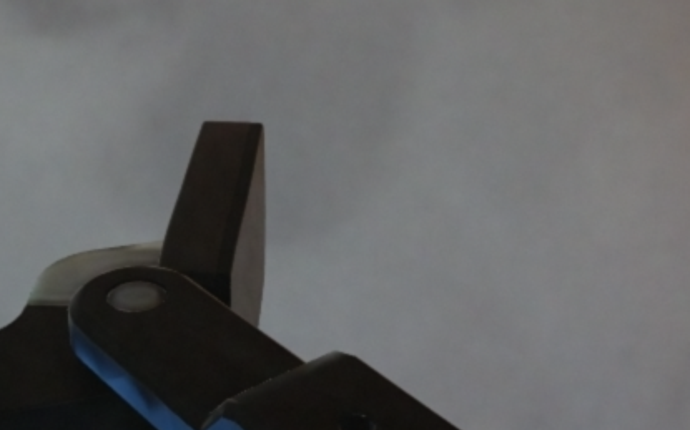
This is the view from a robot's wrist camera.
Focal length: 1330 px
Q1. What's the spatial distance between the point at (97, 191) and the point at (458, 35)?
1: 7 inches
2: 4 inches
3: 2 inches
4: 12 inches
A1. 4

Q2. What's the spatial distance between the point at (137, 263) and the point at (431, 293)?
1: 39 inches
2: 24 inches
A2. 2

Q3. What's the spatial distance between the point at (383, 24) and the point at (162, 389)?
1: 43 inches
2: 14 inches
3: 25 inches
A3. 3

